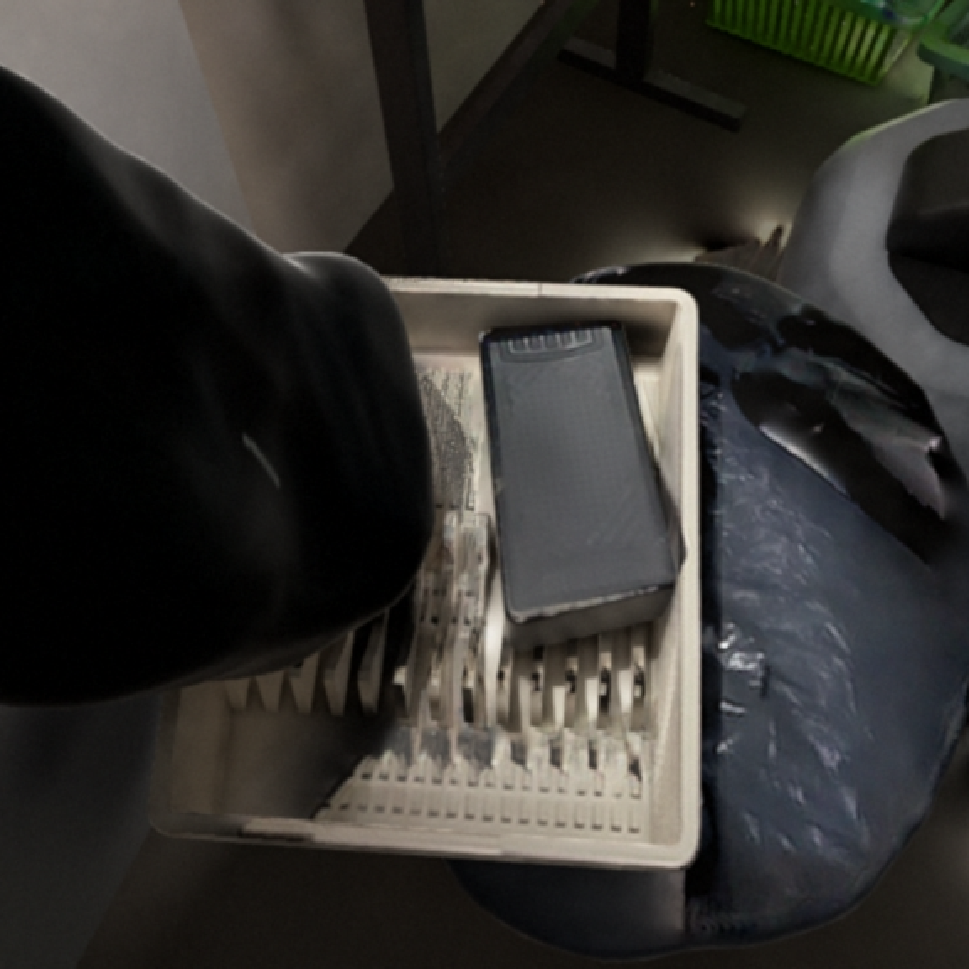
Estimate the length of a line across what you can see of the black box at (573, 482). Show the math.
Real size ≈ 12.6 cm
Edge pixels: (491, 490), (654, 475)
Size in pixels = √((654 − 491)² + (490 − 475)²) = 164 px
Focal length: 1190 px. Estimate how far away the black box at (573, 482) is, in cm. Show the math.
Distance = focal length × real size / size in pixels = 1190 × 12.6 / 164 = 91.4 cm
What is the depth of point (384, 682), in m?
0.907
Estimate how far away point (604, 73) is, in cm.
181.5
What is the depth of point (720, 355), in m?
1.065
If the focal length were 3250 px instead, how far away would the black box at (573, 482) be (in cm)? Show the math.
Distance = focal length × real size / size in pixels = 3250 × 12.6 / 164 = 249.7 cm
